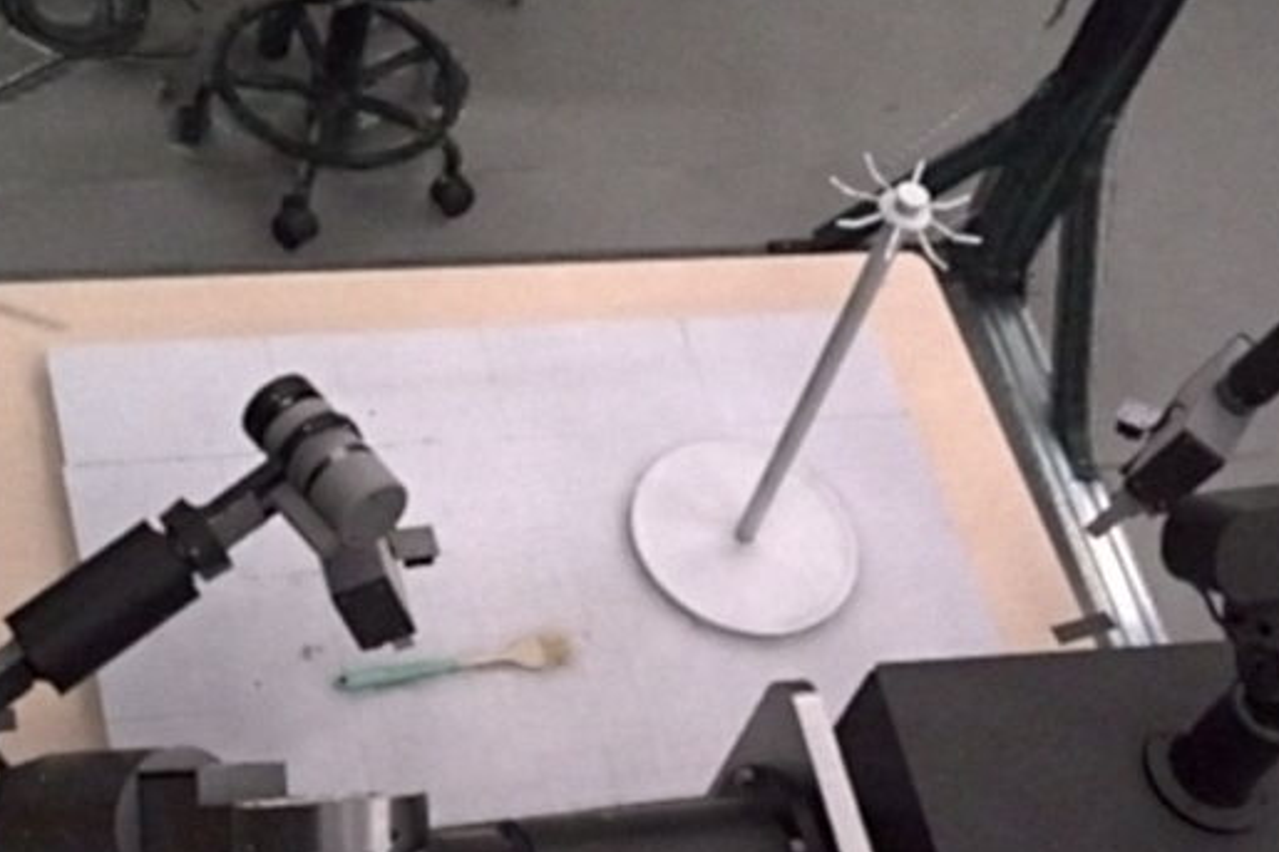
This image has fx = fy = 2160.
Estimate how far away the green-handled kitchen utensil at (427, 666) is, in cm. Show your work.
Real size ≈ 19.9 cm
Opposite edges: (333, 679), (568, 648)
Size in pixels = √((568 - 333)² + (679 - 648)²) = 237 px
Distance from the camera = focal length × real size / size in pixels = 2160 × 19.9 / 237 = 181.4 cm
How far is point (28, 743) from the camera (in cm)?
165.2
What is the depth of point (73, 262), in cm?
272.5
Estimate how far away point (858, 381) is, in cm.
204.2
